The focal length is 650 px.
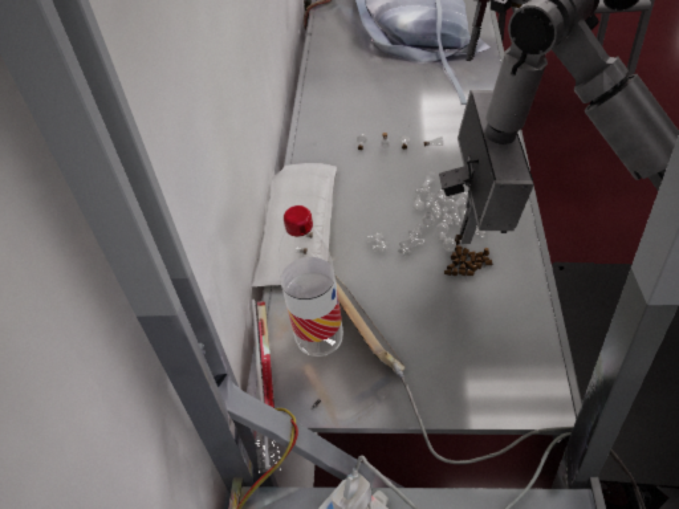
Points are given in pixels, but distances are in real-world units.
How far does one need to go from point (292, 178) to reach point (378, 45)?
1.395 feet

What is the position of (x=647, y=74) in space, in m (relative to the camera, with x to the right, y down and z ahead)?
(1.159, -0.675, 2.459)

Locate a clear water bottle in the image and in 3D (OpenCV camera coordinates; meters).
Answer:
(305, 308), at (-0.039, 0.062, 0.759)

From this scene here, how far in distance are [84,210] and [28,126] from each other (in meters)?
0.07

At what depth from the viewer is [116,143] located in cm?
44.6

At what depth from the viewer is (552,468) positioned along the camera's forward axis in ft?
4.83

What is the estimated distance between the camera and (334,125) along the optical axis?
3.860 ft

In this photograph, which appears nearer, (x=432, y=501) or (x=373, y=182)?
(x=432, y=501)

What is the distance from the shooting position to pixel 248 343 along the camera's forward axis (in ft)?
2.97

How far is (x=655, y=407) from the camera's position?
1196 mm

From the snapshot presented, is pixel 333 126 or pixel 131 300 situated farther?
pixel 333 126

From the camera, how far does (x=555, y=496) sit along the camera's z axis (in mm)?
701

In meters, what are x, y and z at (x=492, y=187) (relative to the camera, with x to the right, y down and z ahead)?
(0.165, -0.072, 0.703)

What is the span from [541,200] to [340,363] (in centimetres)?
141.0

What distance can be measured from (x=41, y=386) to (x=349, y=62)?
1055mm

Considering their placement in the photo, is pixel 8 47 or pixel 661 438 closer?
pixel 8 47

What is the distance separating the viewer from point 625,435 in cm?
116.6

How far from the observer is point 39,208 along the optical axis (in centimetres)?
38.9
